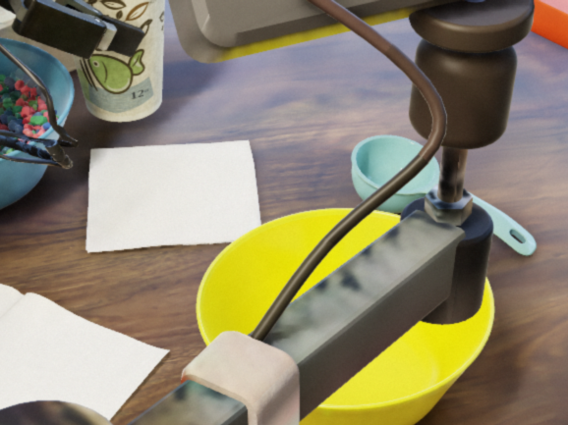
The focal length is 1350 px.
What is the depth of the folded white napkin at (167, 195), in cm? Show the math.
Real size ≈ 12.1 cm
Opposite edges: (88, 200), (257, 191)
Size in pixels = √((257 − 88)² + (200 − 191)²) = 169 px
Depth = focal length × real size / size in pixels = 1350 × 12.1 / 169 = 96.7 cm
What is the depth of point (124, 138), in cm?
103.4
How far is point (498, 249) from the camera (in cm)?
93.9
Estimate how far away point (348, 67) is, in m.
1.117
